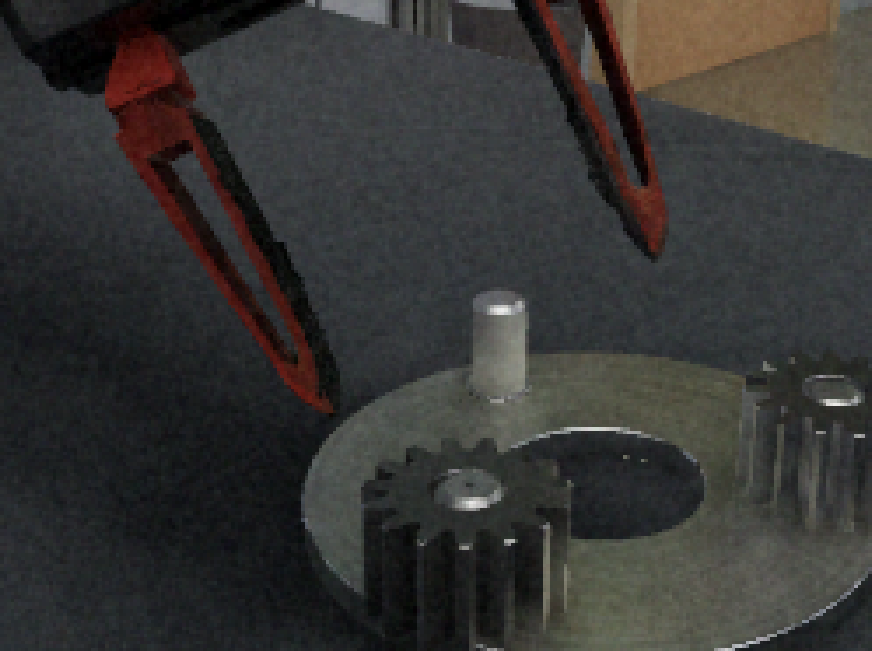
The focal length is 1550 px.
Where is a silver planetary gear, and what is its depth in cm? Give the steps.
Pixel: (425, 540)
Endpoints: (365, 546), (569, 546)
Size in the image = 569 - 365 = 204 px
True size: about 4.1 cm
Distance = focal length * true size / size in the image = 1550 * 4.1 / 204 = 31.2 cm
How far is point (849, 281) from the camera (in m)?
0.505
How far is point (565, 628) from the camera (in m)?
0.313
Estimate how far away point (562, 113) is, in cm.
65.5
